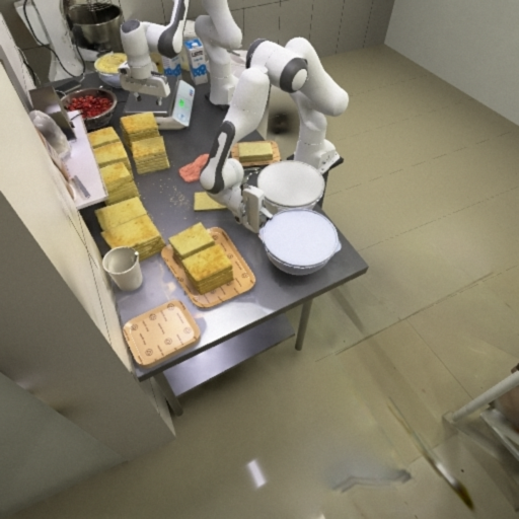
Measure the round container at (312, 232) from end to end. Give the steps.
Physical size ≈ 26.2 cm
Endpoints: (262, 232), (337, 243)
Apparent size = √((337 − 262)² + (243 − 232)²) = 76 px
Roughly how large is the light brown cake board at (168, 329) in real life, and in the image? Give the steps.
Physical size ≈ 21.1 cm
Endpoints: (130, 348), (192, 318)
Apparent size = √((192 − 130)² + (348 − 318)²) = 69 px
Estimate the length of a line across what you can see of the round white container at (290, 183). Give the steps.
Physical size ≈ 26.9 cm
Endpoints: (257, 183), (325, 183)
Apparent size = 325 − 257 = 68 px
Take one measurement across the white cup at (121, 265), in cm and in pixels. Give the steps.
Physical size ≈ 15.3 cm
Endpoints: (118, 247), (126, 290)
Apparent size = √((126 − 118)² + (290 − 247)²) = 44 px
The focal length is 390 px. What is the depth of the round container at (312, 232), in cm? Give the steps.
Distance from the camera = focal length × physical size / apparent size = 390 × 26.2 / 76 = 134.4 cm
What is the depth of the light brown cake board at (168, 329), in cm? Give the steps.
Distance from the camera = focal length × physical size / apparent size = 390 × 21.1 / 69 = 119.3 cm
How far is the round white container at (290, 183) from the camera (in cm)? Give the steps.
Distance from the camera = focal length × physical size / apparent size = 390 × 26.9 / 68 = 154.3 cm
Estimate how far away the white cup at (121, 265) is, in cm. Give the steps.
Distance from the camera = focal length × physical size / apparent size = 390 × 15.3 / 44 = 135.6 cm
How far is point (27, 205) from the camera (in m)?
0.678
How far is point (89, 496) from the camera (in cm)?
165.7
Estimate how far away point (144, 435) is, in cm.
157.6
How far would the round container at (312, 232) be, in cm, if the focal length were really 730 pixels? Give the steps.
Distance from the camera = focal length × physical size / apparent size = 730 × 26.2 / 76 = 251.7 cm
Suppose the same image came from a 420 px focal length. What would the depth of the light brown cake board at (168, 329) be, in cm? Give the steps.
Distance from the camera = focal length × physical size / apparent size = 420 × 21.1 / 69 = 128.4 cm
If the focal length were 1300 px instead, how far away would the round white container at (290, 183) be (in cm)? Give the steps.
Distance from the camera = focal length × physical size / apparent size = 1300 × 26.9 / 68 = 514.3 cm
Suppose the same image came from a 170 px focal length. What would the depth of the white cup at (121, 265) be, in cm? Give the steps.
Distance from the camera = focal length × physical size / apparent size = 170 × 15.3 / 44 = 59.1 cm
